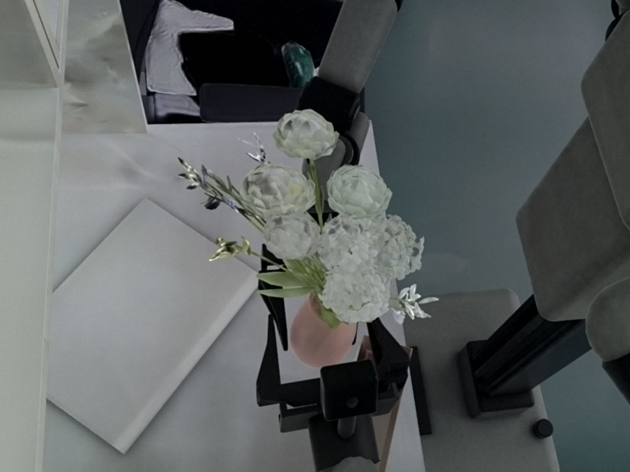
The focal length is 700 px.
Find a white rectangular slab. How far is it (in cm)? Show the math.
Position in the image: (139, 336)
Opposite edges: (60, 408), (199, 233)
Size in pixels = √((199 - 60)² + (408 - 233)²) = 223 px
Actual size ≈ 29.7 cm
Depth = focal length × actual size / size in pixels = 700 × 29.7 / 223 = 93.2 cm
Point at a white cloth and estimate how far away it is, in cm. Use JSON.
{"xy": [164, 55], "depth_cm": 151.9}
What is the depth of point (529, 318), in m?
1.26
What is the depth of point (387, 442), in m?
0.73
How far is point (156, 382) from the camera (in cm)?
93.3
